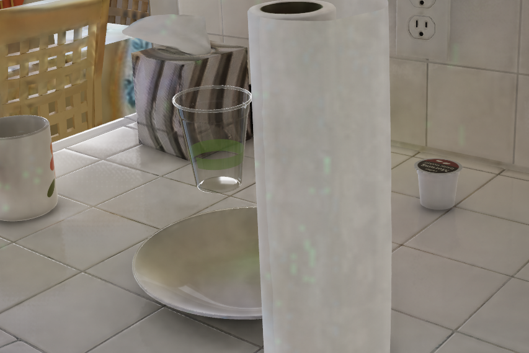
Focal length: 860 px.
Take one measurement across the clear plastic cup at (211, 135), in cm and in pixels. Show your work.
Physical size ≈ 13.1 cm
Opposite edges: (211, 85), (211, 192)
Size in pixels = 192 - 85 = 107 px
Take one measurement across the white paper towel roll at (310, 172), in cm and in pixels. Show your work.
Physical size ≈ 9.6 cm
Opposite edges: (255, 174), (391, 171)
Size in pixels = √((391 - 255)² + (174 - 171)²) = 136 px
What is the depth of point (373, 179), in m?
0.59
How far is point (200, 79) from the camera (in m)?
1.09
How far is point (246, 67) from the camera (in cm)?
114.4
